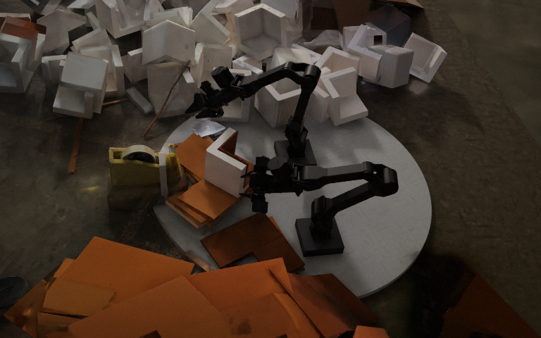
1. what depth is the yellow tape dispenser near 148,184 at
approximately 2.16 meters
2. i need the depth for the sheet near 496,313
approximately 2.05 meters
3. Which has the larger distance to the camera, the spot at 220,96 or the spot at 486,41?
the spot at 486,41
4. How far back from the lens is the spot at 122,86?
approximately 2.60 meters
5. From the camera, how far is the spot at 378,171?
approximately 1.97 meters
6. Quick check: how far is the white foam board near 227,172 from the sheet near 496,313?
approximately 1.02 meters
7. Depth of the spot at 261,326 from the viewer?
approximately 1.59 meters
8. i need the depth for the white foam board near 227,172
approximately 2.15 meters
